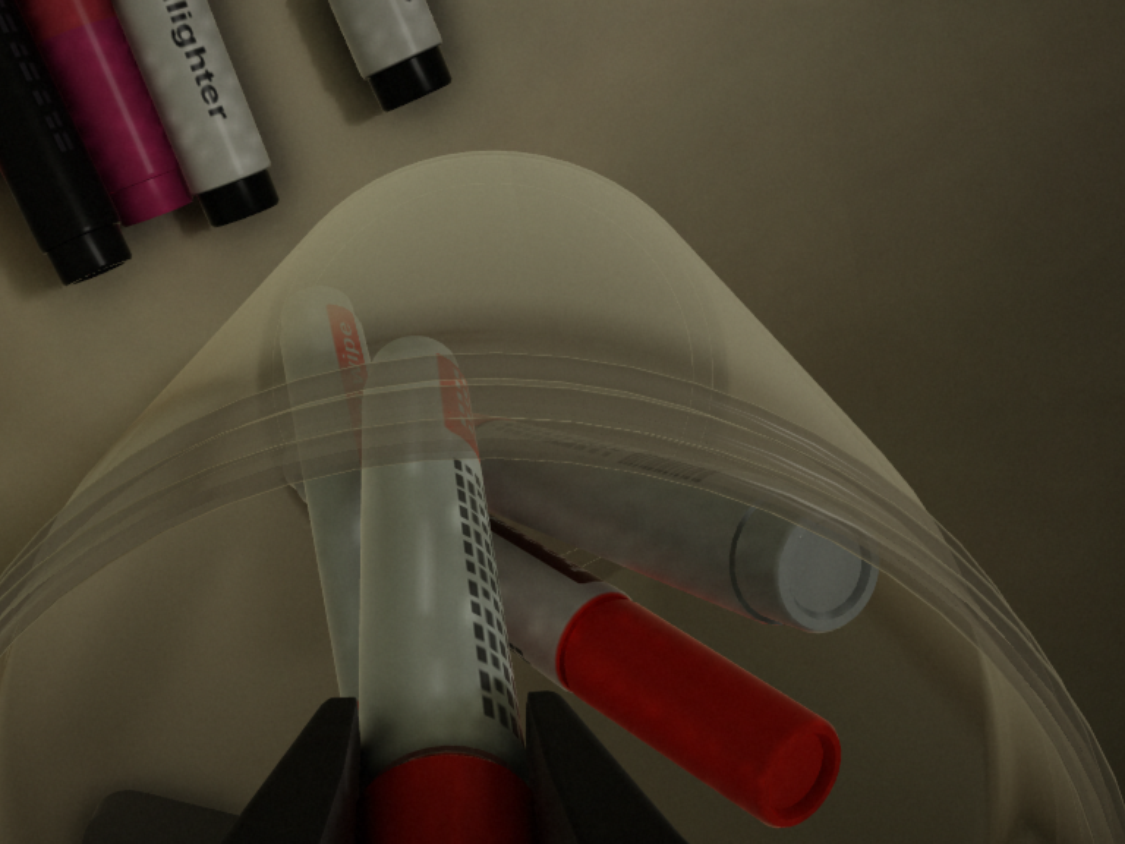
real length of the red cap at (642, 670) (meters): 0.041
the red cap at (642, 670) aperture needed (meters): 0.016
